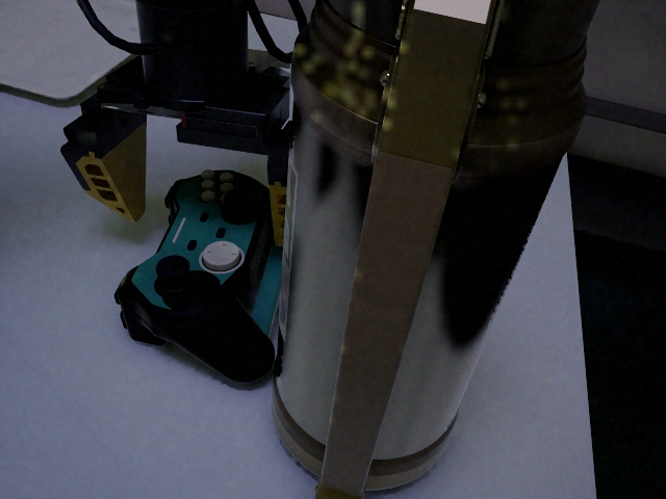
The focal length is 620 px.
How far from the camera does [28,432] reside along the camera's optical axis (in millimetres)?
319

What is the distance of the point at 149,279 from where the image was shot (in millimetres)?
349

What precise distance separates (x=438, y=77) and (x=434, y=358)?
0.417 ft

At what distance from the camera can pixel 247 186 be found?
41.5 centimetres

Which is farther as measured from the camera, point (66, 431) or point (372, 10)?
point (66, 431)

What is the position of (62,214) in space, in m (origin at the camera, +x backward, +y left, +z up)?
(-0.442, 0.192, 0.025)

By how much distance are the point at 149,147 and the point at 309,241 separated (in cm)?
33.2

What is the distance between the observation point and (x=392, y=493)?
0.319 metres

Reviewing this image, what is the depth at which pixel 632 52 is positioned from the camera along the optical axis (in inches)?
38.25

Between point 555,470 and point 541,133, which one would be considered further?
point 555,470

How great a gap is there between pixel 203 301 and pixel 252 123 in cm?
9.9

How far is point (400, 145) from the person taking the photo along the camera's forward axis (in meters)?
0.154

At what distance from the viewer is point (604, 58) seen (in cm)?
95.0

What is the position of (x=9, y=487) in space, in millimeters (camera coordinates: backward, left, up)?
(-298, 154, -114)

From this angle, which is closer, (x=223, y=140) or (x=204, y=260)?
(x=223, y=140)

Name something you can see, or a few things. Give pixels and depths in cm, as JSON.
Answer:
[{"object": "teal black game controller", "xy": [205, 321], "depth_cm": 33.3}]

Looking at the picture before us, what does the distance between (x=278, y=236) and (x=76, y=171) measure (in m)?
0.126

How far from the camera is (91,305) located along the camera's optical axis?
385 millimetres
